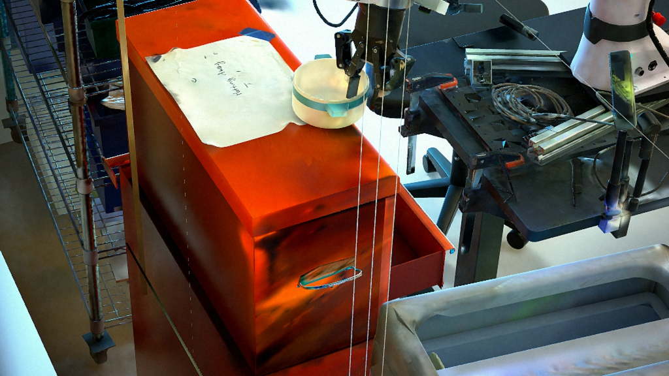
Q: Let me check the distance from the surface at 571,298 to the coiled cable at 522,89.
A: 1.8 feet
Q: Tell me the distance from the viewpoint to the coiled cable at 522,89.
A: 8.6 feet
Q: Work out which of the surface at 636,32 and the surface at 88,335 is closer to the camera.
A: The surface at 636,32
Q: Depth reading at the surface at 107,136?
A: 9.0 feet
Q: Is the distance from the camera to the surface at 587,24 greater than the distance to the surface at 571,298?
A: Yes
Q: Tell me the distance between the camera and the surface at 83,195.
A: 9.0 feet
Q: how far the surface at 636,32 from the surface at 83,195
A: 3.8 feet
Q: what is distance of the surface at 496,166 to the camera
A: 8.2 feet
